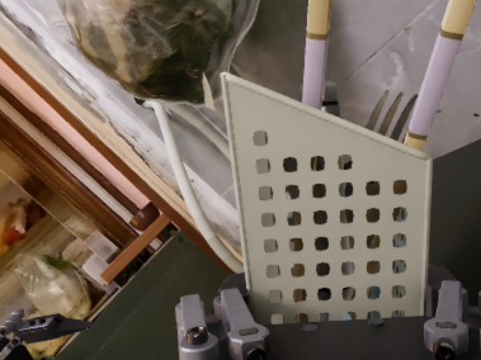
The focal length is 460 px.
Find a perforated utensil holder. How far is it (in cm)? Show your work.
Position in the image: (292, 127)
Edges: (236, 199), (431, 188)
Span in pixels = sqrt((431 - 236)^2 + (199 - 188)^2) = 195 px
Real span: about 7.2 cm
Distance from the camera = focal length * real span / span in pixels = 460 * 7.2 / 195 = 17.0 cm
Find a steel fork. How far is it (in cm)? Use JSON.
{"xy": [400, 122], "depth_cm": 18.0}
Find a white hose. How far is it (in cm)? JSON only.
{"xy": [175, 156], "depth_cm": 68.8}
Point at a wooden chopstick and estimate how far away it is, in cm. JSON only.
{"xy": [438, 79], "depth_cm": 14.9}
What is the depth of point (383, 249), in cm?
17.3
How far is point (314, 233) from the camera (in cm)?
17.3
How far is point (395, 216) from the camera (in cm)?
19.0
